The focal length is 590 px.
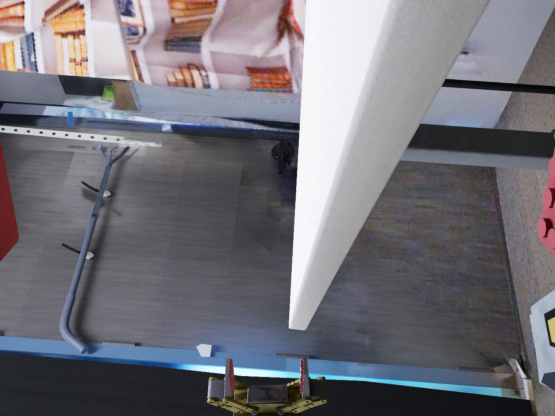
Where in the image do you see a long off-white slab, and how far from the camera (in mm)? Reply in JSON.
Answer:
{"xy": [411, 47], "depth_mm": 141}

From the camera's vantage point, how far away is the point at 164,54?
1.410m

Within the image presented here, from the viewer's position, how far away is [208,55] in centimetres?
140.3

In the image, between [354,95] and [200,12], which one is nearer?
[354,95]

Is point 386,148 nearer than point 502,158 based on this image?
Yes

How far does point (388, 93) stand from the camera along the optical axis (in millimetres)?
163

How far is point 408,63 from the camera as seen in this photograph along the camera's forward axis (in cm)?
14.8

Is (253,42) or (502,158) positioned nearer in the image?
(502,158)

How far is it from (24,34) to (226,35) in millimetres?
480

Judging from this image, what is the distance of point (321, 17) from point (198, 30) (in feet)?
3.349

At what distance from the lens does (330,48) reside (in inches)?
11.98

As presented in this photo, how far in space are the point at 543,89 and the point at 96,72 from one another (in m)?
1.106

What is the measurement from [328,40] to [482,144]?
901 millimetres

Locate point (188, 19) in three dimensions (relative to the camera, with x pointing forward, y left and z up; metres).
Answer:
(1.326, 0.199, 0.421)

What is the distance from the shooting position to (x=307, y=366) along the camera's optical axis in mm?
725

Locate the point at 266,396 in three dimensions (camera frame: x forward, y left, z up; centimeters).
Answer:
(77.9, 1.4, -24.7)

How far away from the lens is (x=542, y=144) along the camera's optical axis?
1.146 meters

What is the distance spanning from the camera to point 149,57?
142.1 centimetres
